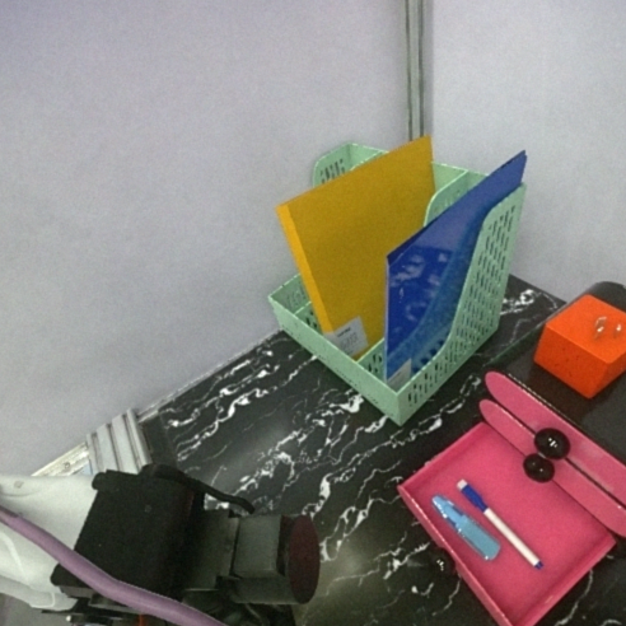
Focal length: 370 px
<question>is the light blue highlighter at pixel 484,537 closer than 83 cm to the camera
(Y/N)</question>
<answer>Y.</answer>
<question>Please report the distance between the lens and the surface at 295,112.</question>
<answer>58.4 cm.</answer>
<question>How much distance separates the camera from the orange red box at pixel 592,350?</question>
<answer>32.1 cm.</answer>
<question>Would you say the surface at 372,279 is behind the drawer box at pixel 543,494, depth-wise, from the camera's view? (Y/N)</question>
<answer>Y.</answer>
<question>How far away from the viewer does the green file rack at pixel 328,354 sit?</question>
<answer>62.7 cm.</answer>
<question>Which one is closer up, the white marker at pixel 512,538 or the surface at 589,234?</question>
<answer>The white marker at pixel 512,538.</answer>
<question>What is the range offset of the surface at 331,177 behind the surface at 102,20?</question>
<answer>25.8 cm.</answer>
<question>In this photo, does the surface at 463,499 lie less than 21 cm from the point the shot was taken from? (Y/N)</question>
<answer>N.</answer>
